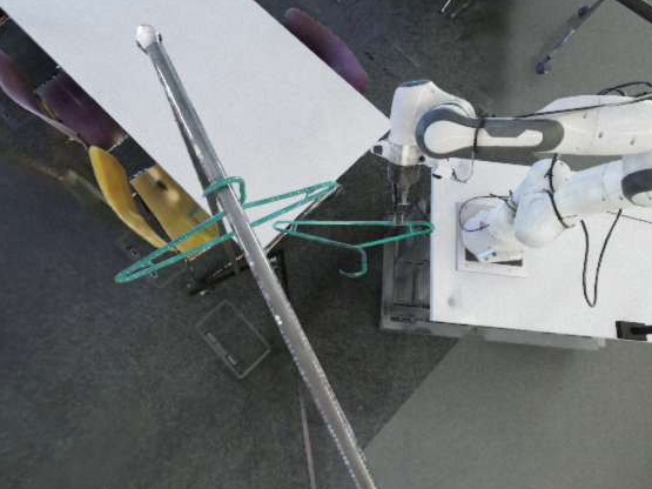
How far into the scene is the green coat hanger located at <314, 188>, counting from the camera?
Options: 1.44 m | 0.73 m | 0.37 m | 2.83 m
0.73 m
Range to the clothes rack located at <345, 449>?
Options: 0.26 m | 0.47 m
0.47 m
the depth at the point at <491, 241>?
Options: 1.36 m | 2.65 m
1.36 m
